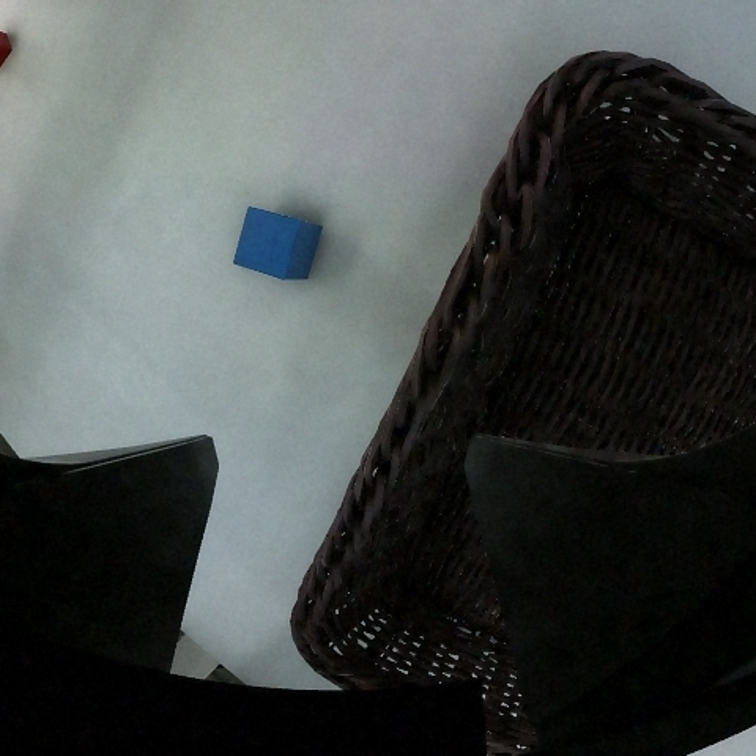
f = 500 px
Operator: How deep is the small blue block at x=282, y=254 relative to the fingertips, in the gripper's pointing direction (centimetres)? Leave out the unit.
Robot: 12.5
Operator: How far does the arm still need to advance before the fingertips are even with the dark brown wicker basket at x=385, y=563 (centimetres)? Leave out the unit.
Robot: 4.0
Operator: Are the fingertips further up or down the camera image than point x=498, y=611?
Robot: Up.
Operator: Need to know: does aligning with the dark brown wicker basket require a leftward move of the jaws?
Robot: No.
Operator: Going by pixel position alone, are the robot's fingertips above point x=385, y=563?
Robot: Yes.
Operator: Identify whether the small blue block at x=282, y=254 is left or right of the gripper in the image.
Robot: left
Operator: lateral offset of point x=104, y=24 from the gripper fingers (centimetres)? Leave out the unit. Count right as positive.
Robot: -16.7
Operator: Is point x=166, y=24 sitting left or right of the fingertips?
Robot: left
